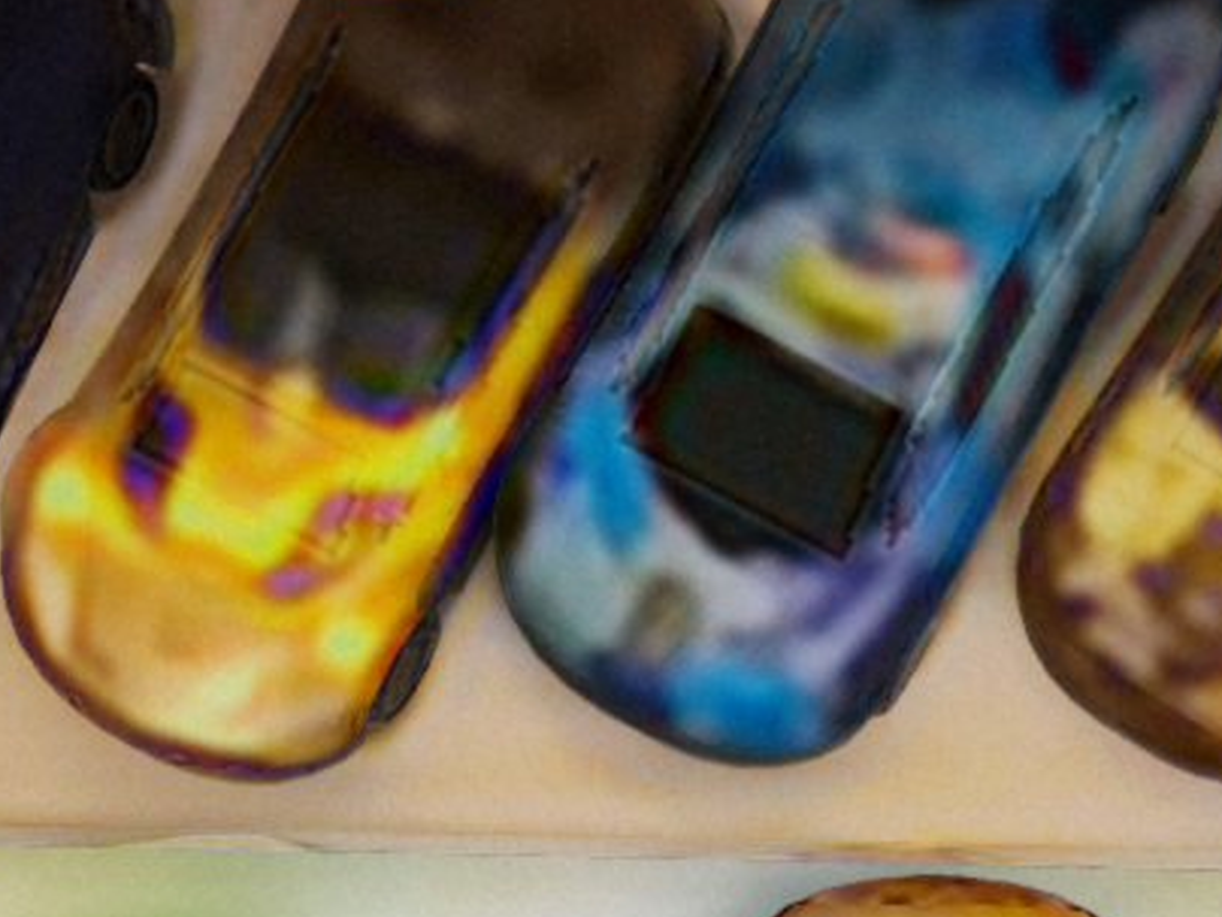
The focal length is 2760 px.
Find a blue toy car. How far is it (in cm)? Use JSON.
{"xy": [911, 246], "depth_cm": 19.0}
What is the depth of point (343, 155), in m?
0.195
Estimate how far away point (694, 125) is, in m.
0.200
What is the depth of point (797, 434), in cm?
19.1
